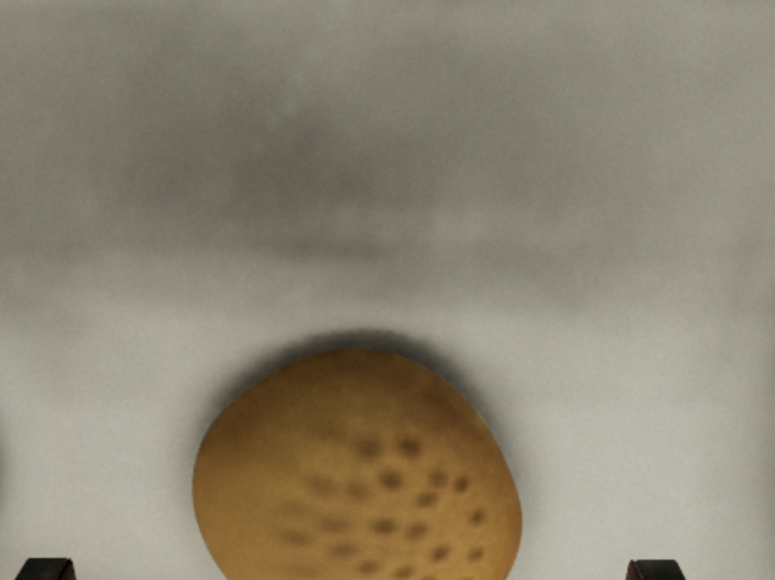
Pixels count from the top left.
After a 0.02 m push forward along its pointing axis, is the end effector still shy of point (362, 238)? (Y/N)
Y

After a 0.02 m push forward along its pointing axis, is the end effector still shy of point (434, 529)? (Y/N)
N

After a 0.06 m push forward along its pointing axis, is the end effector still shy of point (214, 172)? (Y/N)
N

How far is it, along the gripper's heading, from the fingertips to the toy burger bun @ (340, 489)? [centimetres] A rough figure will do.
1

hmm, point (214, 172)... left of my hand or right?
left

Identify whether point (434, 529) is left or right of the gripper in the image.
right

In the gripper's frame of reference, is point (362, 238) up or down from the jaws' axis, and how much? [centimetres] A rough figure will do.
5 up

